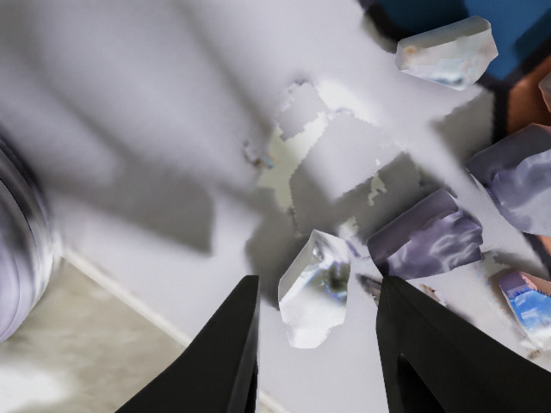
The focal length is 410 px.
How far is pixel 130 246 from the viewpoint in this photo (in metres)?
0.091

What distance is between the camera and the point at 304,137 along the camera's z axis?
0.079m

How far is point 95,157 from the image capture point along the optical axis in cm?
8.1

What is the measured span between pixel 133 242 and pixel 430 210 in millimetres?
63

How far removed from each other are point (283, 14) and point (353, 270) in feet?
0.185

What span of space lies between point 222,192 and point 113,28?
0.035m

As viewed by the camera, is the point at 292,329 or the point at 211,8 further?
the point at 292,329

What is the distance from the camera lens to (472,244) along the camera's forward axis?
80 millimetres

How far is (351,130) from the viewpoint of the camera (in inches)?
3.10

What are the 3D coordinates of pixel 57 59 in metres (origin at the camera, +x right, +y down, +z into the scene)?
(-0.038, -0.026, 0.072)

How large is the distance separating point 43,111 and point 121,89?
16mm

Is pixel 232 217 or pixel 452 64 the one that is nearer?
pixel 452 64

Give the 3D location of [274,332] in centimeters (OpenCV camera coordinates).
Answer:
(0.0, 3.2, 10.4)

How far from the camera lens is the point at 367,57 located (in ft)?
0.237

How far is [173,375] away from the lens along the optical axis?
44 mm

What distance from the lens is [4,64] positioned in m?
0.072
